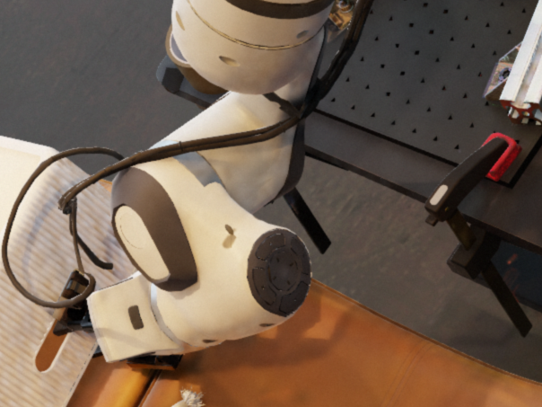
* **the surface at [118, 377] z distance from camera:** 1.72 meters
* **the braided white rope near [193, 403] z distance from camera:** 1.67 meters
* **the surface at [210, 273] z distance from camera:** 1.44 meters
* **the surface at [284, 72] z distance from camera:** 1.29 meters
